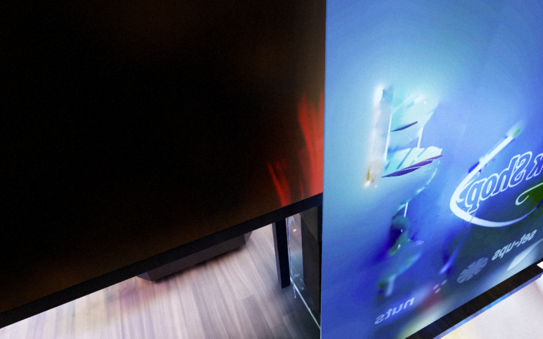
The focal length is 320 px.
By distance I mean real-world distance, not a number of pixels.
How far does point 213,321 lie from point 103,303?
1.794ft

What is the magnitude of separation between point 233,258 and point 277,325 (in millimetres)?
424

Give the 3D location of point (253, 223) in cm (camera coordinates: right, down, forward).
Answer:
(-3.4, 10.2, 59.7)

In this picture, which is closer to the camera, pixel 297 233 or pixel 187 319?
pixel 187 319

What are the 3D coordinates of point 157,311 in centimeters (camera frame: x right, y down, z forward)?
(-51.1, 63.5, 142.2)

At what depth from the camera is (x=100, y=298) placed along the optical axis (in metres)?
1.50

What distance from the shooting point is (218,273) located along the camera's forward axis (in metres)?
1.56

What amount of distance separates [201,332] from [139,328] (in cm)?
27.9

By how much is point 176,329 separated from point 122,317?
0.27 meters

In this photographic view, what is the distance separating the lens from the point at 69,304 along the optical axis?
1485mm

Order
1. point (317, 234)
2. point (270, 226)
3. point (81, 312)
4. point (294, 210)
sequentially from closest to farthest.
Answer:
1. point (294, 210)
2. point (317, 234)
3. point (81, 312)
4. point (270, 226)

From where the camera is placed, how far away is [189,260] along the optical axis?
154.9 centimetres

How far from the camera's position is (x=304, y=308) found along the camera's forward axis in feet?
4.51

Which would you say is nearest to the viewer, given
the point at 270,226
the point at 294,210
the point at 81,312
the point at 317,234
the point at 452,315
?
the point at 294,210

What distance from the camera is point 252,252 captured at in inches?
64.86

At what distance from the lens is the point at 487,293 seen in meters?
1.36

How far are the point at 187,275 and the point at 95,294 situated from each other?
43.8cm

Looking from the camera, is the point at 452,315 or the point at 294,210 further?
the point at 452,315

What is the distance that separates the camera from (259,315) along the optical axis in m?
1.37

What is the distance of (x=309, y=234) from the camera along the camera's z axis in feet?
3.90

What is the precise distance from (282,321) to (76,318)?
92.4 cm

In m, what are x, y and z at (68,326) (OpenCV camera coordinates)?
(-0.893, 0.691, 1.397)
